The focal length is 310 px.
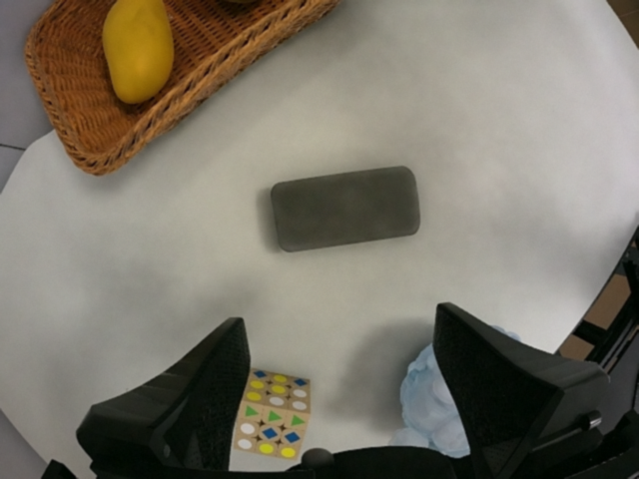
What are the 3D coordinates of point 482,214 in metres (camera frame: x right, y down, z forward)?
(0.153, -0.024, 0.265)

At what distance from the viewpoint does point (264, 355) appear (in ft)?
0.88

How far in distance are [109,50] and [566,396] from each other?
1.010 feet

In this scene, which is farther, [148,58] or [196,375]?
[148,58]

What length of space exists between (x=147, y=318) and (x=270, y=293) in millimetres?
125

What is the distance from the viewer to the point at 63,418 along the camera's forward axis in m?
0.27

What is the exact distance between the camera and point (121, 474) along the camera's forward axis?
0.04m

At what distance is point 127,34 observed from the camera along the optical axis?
16.7cm

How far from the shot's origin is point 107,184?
0.25 m

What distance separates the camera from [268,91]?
0.25 m

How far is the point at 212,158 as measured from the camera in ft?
0.82

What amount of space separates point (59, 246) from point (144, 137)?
0.668 ft

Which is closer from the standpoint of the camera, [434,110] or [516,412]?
[516,412]

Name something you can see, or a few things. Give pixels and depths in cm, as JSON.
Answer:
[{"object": "wooden puzzle cube", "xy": [260, 418], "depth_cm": 21.4}, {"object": "yellow mango", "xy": [131, 32], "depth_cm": 16.8}]

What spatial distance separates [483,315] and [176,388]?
11.40 inches

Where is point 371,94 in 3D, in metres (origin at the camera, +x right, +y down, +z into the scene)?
(0.046, -0.127, 0.251)

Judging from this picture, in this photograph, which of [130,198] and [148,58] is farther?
[130,198]

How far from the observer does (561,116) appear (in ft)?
0.85
